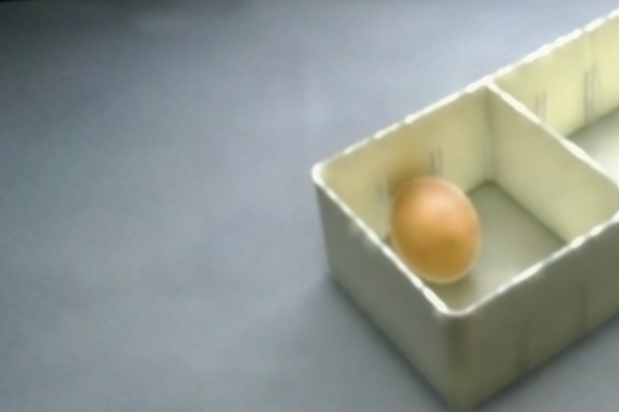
Judging by the image, how wide do you think the brown egg at (x=440, y=213) is in cm? Digits only.
4.4
